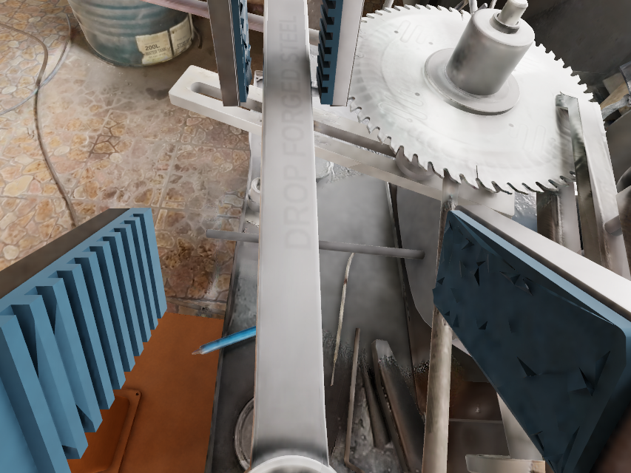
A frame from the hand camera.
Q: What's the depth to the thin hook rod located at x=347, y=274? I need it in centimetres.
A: 48.3
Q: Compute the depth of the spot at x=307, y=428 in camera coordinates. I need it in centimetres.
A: 8.2
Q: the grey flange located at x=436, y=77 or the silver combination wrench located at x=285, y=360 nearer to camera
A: silver combination wrench
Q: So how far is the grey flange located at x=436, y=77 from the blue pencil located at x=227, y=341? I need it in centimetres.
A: 33.0
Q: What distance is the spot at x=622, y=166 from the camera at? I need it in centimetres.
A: 32.0
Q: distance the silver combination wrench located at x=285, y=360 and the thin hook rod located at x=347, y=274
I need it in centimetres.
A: 39.9
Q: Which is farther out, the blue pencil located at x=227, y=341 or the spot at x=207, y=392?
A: spot at x=207, y=392
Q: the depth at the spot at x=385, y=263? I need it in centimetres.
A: 51.2
